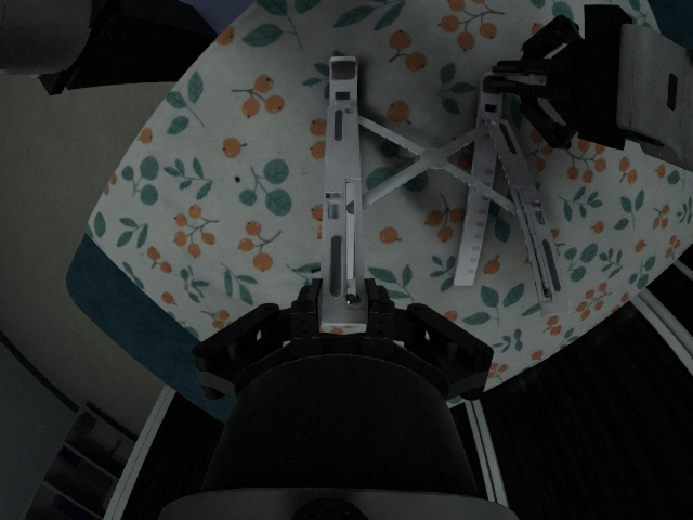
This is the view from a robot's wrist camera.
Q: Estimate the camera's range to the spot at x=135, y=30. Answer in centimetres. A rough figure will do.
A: 32 centimeters
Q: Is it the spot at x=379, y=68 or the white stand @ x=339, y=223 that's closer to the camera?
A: The white stand @ x=339, y=223
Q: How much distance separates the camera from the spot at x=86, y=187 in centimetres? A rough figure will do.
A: 112 centimeters
